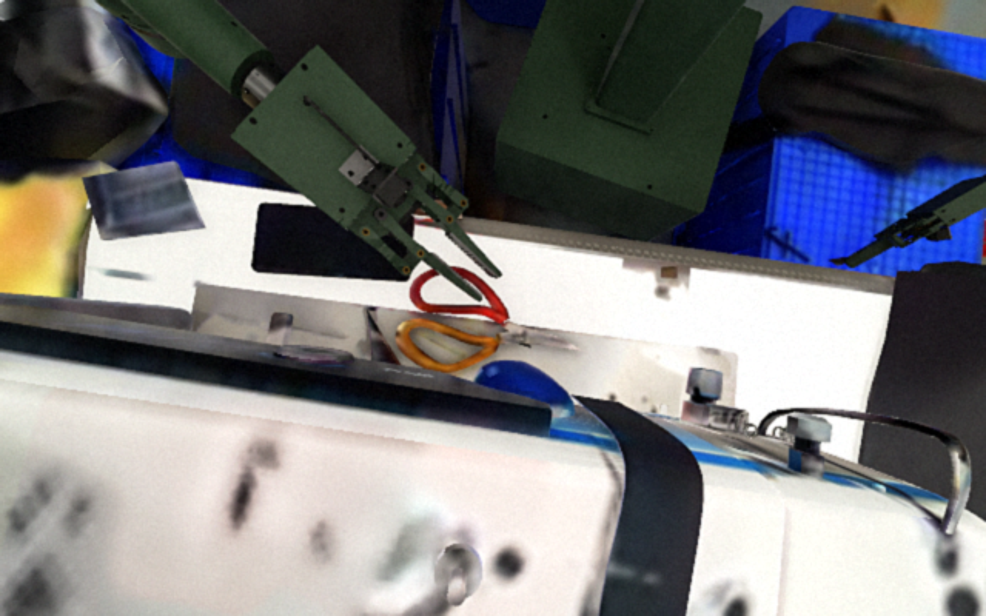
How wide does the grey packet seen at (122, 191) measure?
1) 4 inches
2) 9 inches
1)
